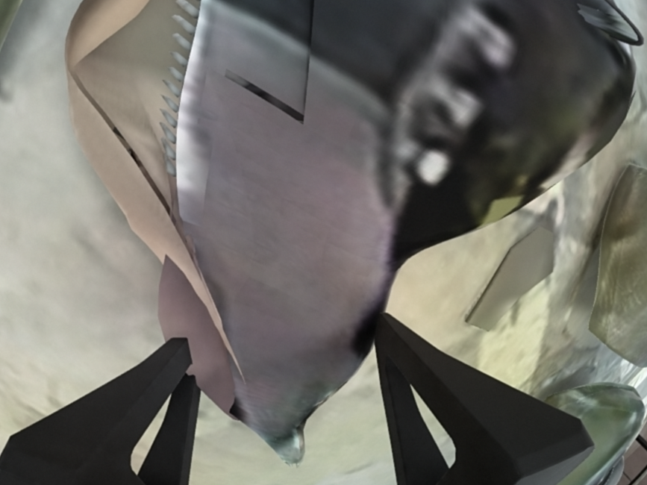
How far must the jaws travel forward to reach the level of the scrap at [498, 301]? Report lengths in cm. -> 3.8 centimeters.
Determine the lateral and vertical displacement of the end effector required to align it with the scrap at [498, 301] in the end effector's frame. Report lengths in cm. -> 11.3 centimeters to the right, 2.2 centimeters down.
